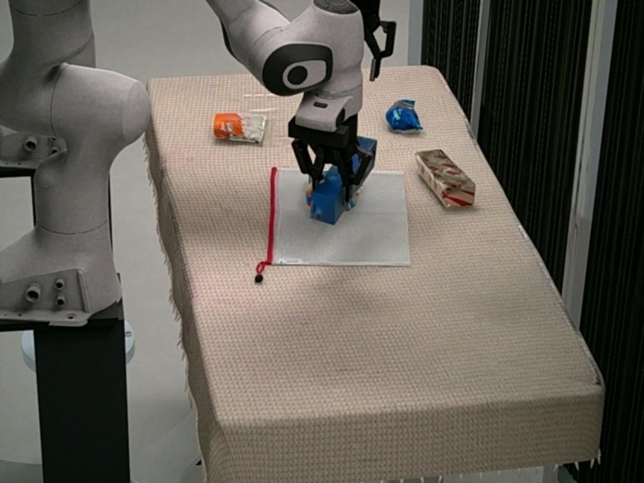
* **Euclidean distance the rounded rectangular box at (455,180) to the small blue snack packet at (405,114):** 0.3 meters
* **the surface at (40,253) distance from the surface at (332,64):** 0.5 meters
* **more distant of the small blue snack packet at (405,114) / the surface at (40,253):** the small blue snack packet at (405,114)
* **viewer distance to the rounded rectangular box at (455,180):** 3.0 meters
* **the surface at (69,20) z-depth:** 2.5 meters
* **range the surface at (69,20) to the surface at (82,298):** 0.5 meters
* **true distance the surface at (47,246) to the surface at (251,46):** 0.4 meters
